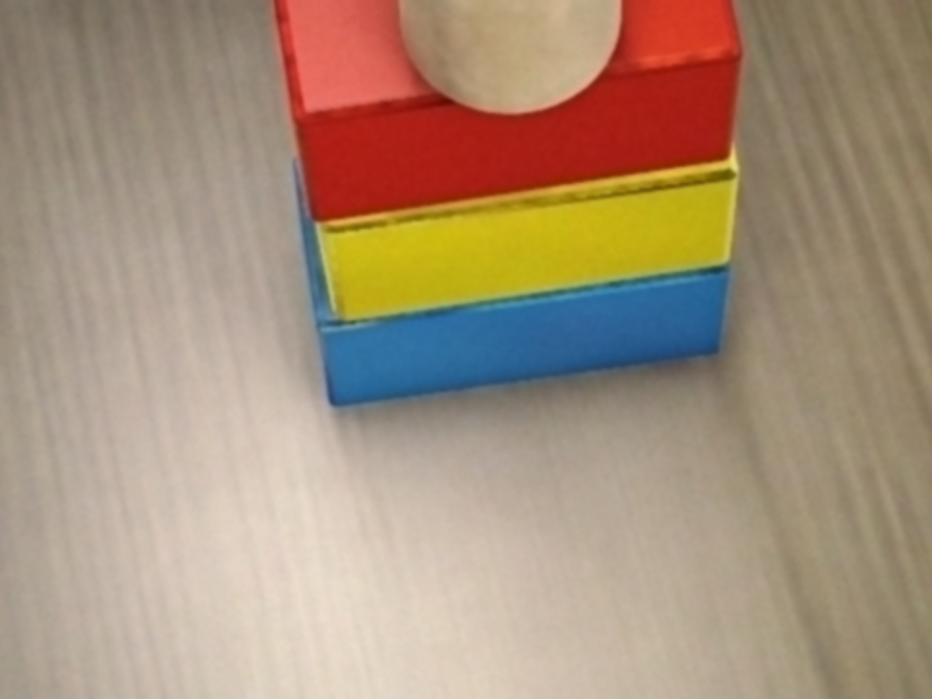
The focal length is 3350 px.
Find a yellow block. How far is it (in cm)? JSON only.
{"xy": [665, 220], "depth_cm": 47.8}
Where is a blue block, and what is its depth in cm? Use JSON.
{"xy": [354, 371], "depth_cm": 50.8}
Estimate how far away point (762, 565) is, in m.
0.51
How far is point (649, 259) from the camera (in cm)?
48.8
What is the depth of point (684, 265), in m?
0.49
